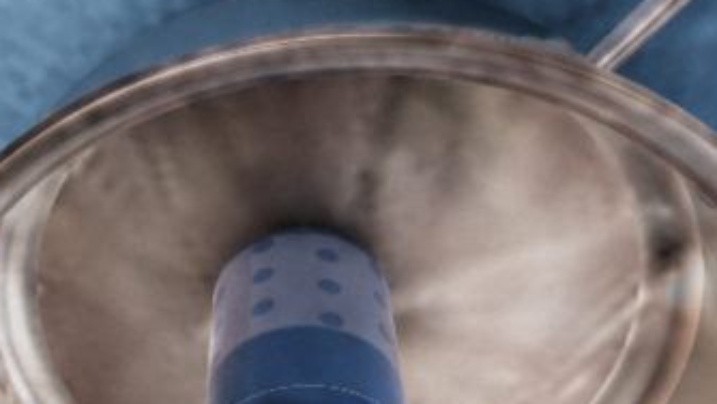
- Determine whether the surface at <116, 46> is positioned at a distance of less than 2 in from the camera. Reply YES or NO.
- NO
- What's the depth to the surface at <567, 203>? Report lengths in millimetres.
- 129 mm, roughly.
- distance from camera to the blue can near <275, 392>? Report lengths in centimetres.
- The depth is 10.1 cm.
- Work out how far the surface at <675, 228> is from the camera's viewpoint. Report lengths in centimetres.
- Close to 13.0 cm.
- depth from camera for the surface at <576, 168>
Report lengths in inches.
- About 5.0 in from the camera.
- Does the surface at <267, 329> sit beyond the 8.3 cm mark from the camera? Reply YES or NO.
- YES
